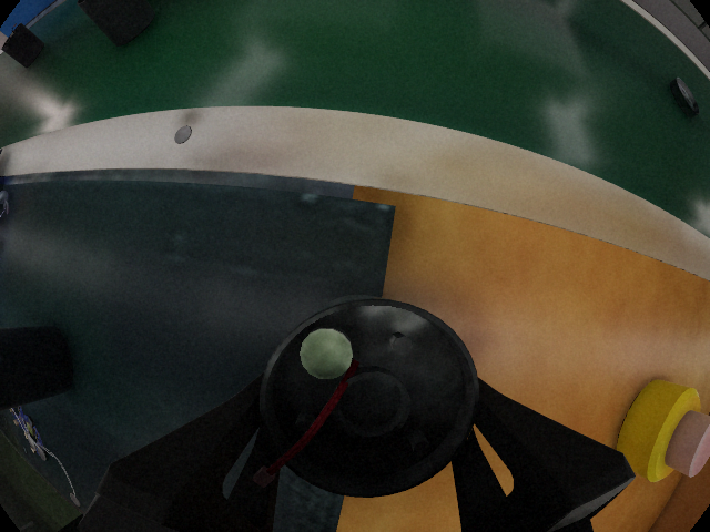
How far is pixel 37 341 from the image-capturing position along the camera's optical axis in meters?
0.119

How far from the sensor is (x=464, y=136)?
0.162 metres

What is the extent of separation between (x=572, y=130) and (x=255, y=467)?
0.278 meters

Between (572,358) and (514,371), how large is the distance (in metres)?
0.048

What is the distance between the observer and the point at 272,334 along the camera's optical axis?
5.92 inches

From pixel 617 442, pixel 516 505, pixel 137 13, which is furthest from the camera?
pixel 137 13

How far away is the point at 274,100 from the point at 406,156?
9.6 centimetres

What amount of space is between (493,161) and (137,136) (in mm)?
254

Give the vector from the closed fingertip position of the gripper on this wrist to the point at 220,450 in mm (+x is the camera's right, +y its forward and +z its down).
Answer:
(-33, -57, -1)

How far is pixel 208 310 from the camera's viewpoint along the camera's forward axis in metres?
0.152

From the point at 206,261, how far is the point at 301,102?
11.6 centimetres

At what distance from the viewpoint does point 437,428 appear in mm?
77

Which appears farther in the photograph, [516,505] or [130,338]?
[130,338]

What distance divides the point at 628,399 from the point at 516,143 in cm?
21.7

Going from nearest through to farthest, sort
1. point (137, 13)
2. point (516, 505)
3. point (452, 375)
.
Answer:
point (516, 505) < point (452, 375) < point (137, 13)

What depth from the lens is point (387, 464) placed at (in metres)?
0.076

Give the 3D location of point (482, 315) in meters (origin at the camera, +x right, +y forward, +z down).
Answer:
(0.071, 0.152, 0.027)

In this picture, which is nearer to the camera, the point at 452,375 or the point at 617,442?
the point at 452,375

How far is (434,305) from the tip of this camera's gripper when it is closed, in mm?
63

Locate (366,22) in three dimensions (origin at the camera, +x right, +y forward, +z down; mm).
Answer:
(9, 176, -191)

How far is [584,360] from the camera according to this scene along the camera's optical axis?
5.80 inches

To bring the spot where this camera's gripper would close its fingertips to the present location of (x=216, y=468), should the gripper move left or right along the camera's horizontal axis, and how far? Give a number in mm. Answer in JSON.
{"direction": "left", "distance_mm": 33}

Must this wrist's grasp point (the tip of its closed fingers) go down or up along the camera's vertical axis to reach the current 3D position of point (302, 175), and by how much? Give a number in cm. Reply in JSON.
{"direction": "up", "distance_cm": 9.2}

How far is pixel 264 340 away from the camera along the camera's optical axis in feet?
0.493

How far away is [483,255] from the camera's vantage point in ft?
0.508

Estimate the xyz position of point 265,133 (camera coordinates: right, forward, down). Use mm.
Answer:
(-55, 164, -82)
